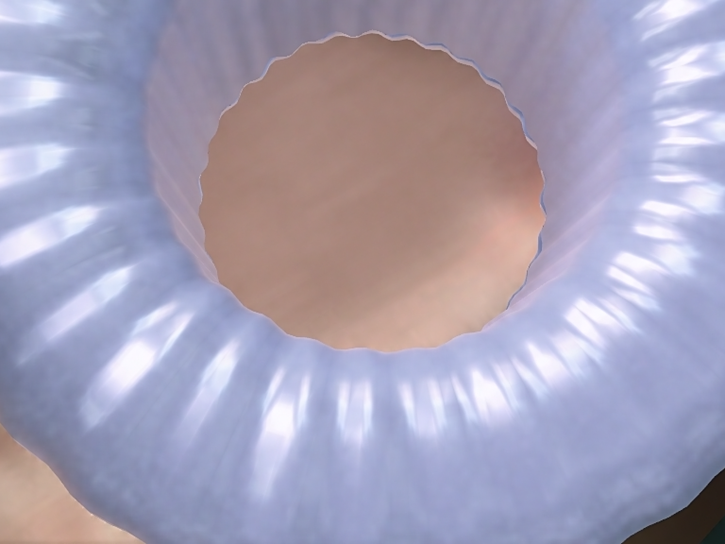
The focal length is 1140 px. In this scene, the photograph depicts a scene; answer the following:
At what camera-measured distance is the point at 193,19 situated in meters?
0.08

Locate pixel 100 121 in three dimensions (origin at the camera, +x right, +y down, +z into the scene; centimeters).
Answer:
(-1.7, -1.0, 7.3)

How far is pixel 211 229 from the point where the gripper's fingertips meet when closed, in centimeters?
10.0

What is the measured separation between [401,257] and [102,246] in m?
0.13

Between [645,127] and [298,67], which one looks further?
[298,67]

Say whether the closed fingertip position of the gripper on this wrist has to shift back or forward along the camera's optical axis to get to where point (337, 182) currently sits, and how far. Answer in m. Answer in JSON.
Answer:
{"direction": "forward", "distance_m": 0.098}

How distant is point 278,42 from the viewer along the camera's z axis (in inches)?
4.08

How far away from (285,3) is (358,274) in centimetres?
10.3

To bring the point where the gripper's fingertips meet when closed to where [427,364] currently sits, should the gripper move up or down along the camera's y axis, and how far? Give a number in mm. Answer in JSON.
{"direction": "down", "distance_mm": 24}

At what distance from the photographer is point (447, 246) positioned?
0.643 feet

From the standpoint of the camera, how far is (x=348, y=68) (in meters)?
0.20

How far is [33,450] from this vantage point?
0.237 feet

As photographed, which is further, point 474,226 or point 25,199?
point 474,226

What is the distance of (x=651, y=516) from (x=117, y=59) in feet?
0.15

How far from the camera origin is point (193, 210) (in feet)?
0.33

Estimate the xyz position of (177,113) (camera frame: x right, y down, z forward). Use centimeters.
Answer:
(-1.4, -1.2, 8.8)

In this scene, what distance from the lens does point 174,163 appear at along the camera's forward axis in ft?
0.29

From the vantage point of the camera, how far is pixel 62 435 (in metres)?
0.07

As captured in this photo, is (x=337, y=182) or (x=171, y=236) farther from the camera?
(x=337, y=182)

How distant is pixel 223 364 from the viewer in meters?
0.07

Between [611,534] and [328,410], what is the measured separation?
0.02 meters

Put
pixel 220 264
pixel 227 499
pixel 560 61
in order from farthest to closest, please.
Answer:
pixel 220 264
pixel 560 61
pixel 227 499

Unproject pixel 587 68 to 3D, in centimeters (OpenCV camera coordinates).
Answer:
(1.7, -1.5, 8.4)

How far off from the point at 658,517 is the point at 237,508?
2.6 centimetres

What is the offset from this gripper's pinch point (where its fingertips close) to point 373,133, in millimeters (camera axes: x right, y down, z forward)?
(1, -6, 99)

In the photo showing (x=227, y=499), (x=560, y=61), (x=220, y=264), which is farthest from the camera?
(x=220, y=264)
